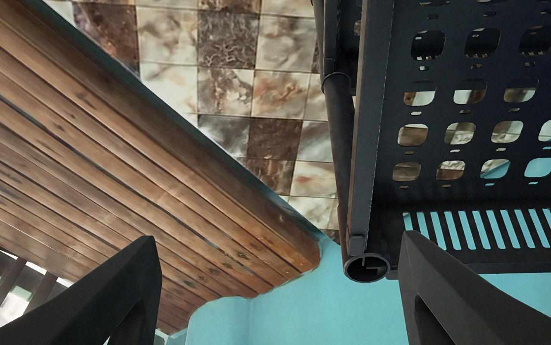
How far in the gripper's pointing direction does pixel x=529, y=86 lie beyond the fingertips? 22.1cm
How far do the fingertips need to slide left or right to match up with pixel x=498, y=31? 15.2cm to the right
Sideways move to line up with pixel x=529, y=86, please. 16.9cm to the right
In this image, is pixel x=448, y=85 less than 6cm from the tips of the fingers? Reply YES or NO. NO
